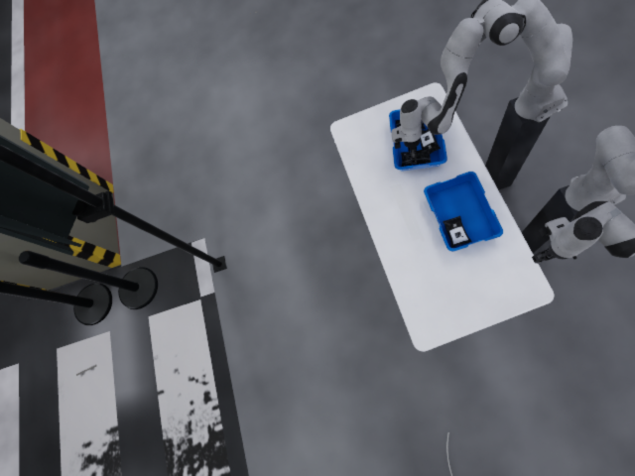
Quick one: depth of the spot at pixel (x=283, y=235)?
A) 4.2 feet
B) 9.2 feet
Answer: B) 9.2 feet
how far away is the blue bin at pixel (x=478, y=211) from the camera in this shot
A) 2.0 feet
B) 5.7 feet
C) 3.4 feet
Answer: B) 5.7 feet
Which is the far one, the spot at pixel (x=449, y=428) or the black package at pixel (x=455, y=238)?
A) the spot at pixel (x=449, y=428)
B) the black package at pixel (x=455, y=238)
Answer: A) the spot at pixel (x=449, y=428)
Depth of the spot at pixel (x=198, y=346) from the viewer?
A) 18.5 feet
B) 8.8 feet
C) 12.7 feet
Answer: B) 8.8 feet
the camera and the spot at pixel (x=340, y=104) more than 18 feet apart?
A) Yes
B) No
Answer: B) No
